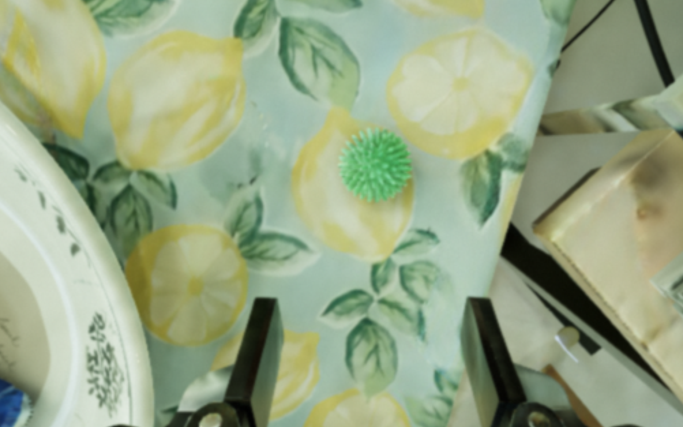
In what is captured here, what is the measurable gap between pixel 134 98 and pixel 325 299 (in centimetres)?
15.8

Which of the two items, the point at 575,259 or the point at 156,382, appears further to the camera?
the point at 156,382

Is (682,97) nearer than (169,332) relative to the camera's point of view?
Yes

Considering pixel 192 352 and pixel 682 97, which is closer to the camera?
pixel 682 97

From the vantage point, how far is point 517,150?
0.225 meters

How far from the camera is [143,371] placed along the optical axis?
18.4 cm

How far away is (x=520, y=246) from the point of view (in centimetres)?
79.5

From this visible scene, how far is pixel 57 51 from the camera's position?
0.763 ft

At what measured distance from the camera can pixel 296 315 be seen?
250mm

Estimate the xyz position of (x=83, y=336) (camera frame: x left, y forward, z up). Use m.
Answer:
(0.150, 0.244, -0.072)

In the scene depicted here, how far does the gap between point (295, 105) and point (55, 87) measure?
13.2 centimetres

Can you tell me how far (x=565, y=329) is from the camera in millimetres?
879

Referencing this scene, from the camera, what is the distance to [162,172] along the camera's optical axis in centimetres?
24.1

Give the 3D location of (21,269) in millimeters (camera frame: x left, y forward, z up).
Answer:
(183, 243, -32)

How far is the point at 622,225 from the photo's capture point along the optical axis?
0.223 metres

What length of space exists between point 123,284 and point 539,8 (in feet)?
0.809

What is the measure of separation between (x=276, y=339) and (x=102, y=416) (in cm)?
17.9
